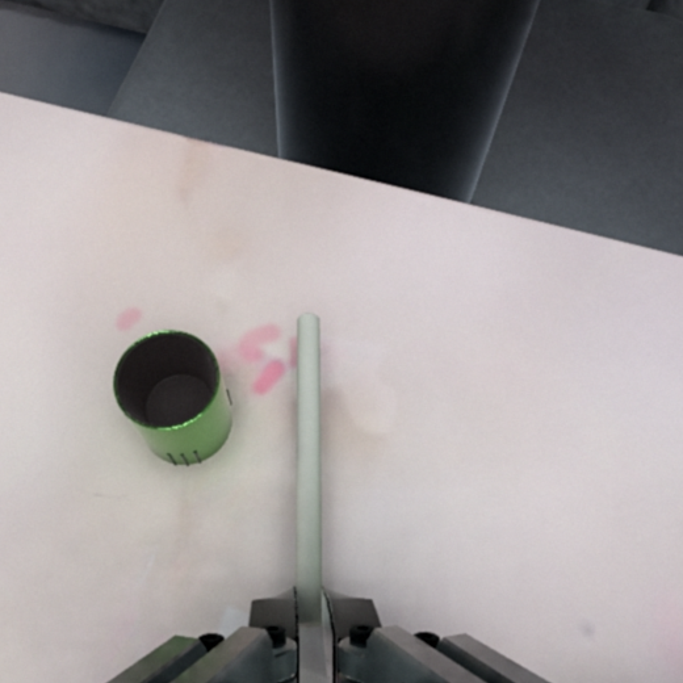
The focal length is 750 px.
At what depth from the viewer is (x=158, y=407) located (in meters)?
0.270

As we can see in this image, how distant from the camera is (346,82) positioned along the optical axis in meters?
0.352

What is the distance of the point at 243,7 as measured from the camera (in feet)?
2.158

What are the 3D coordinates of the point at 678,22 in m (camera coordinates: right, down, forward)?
(0.284, -0.269, 0.667)

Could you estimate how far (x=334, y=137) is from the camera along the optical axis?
0.390m

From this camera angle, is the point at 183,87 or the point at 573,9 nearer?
the point at 183,87

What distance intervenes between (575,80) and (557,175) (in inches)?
3.80

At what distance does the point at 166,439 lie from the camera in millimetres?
247

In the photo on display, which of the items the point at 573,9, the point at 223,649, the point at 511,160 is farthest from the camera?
the point at 573,9

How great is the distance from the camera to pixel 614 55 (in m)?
0.648

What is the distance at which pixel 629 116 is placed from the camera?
0.623 metres

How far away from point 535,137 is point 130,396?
0.458 m

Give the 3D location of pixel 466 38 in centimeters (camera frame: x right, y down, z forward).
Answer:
(5.3, -12.8, 32.8)

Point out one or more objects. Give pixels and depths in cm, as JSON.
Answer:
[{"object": "green cylindrical container", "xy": [159, 380], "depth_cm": 27.3}, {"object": "pale grey-green stick", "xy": [311, 329], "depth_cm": 26.0}]

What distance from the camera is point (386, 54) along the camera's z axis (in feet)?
1.085

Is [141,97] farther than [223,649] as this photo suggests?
Yes

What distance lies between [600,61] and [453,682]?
62.7cm

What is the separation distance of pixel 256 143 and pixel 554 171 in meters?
0.233
